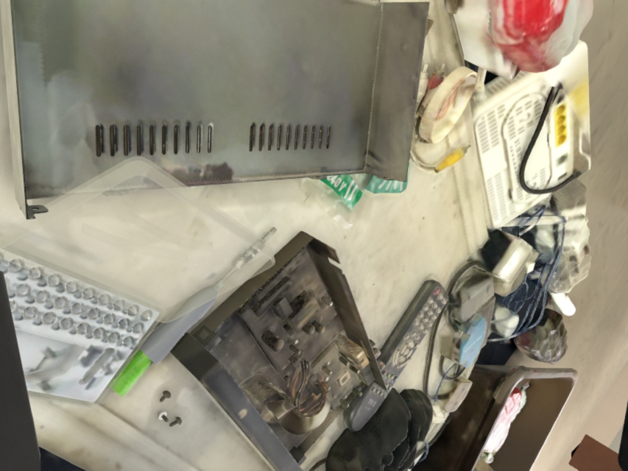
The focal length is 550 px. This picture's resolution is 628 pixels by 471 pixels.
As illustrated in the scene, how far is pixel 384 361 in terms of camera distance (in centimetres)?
61.0

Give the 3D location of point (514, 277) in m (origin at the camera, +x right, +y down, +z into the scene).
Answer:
(0.265, 0.055, 0.717)

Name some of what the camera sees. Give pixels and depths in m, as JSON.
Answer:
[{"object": "round cream ring", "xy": [450, 97], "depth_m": 0.479}]

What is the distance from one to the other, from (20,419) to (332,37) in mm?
338

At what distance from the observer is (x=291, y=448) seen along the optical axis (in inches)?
22.18

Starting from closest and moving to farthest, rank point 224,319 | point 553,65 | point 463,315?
point 224,319
point 553,65
point 463,315

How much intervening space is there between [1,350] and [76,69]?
0.789ft

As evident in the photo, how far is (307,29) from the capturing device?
13.72 inches

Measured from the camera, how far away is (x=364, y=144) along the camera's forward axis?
1.347ft

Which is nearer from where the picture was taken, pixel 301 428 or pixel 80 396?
pixel 80 396

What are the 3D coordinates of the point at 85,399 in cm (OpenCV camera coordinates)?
(-14.1, 10.2, 34.0)

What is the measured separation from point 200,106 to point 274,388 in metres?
0.255

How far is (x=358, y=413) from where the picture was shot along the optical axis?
2.008 feet

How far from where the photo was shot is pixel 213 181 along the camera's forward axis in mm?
335

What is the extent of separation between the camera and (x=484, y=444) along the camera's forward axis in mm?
791

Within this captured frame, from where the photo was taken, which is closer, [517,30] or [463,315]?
[517,30]

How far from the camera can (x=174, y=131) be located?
310 millimetres

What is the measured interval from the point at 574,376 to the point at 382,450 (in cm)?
64.9
